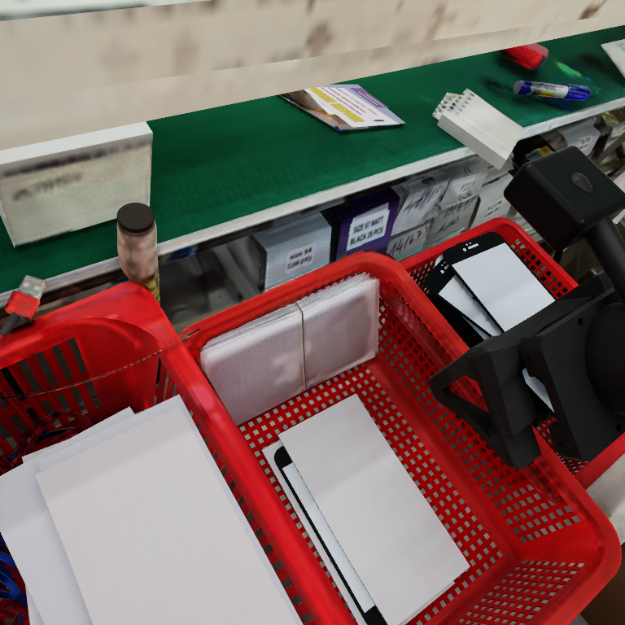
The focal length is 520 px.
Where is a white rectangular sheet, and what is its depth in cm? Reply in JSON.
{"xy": [411, 544], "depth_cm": 40.7}
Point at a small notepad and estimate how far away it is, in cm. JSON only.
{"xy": [501, 133], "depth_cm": 48.9}
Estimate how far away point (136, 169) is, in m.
0.331
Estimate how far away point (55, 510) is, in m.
0.264
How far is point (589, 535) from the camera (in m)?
0.369
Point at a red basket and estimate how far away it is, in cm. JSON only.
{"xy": [580, 545], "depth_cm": 37.4}
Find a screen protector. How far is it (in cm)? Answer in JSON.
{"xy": [500, 269], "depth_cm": 45.0}
